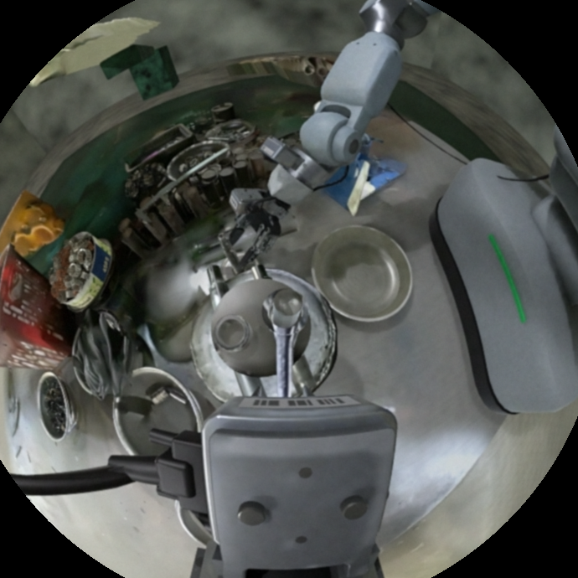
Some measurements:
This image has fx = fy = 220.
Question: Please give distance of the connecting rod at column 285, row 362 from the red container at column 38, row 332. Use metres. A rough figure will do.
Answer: 0.63 metres

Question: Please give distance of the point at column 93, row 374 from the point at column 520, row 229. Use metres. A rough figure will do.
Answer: 0.88 metres

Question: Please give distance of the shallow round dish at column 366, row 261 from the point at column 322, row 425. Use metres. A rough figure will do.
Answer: 0.51 metres

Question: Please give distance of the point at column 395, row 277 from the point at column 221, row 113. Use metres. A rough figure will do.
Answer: 0.95 metres

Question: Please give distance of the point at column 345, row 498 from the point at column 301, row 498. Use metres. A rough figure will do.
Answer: 0.01 metres

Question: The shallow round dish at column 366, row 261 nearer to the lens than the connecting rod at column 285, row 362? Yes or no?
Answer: no

